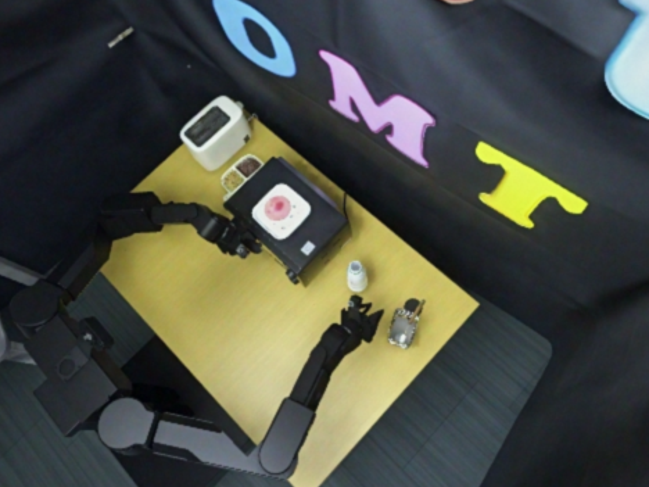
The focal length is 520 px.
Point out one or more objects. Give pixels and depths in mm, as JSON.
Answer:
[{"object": "white square tray", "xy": [298, 214], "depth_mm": 1604}, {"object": "white toaster", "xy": [211, 138], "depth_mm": 1765}, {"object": "wire basket", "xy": [401, 328], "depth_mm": 1657}, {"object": "black toaster oven", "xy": [318, 225], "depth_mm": 1590}, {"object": "white plastic bottle", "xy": [357, 278], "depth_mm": 1572}]

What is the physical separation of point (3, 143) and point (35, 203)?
0.382 m

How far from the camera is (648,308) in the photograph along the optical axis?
50.62 inches

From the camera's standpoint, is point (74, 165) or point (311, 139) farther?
point (74, 165)

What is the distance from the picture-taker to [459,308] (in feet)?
5.473

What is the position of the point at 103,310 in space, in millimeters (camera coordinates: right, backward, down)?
(-1100, -2571, 331)

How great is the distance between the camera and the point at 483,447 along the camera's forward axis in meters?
2.221

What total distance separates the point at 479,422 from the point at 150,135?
199.5cm

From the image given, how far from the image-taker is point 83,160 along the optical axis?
7.658ft

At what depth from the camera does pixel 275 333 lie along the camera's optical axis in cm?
169.7

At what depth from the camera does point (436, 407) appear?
228.8 cm

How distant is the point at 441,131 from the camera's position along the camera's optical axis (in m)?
1.273

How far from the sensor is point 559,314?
1971mm

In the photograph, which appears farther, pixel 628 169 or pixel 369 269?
pixel 369 269

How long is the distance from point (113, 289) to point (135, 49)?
1204 mm

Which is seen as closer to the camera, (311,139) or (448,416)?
(311,139)

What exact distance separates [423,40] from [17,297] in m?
1.166

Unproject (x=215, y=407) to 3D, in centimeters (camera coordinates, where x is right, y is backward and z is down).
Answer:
(-44.5, -212.8, 66.8)
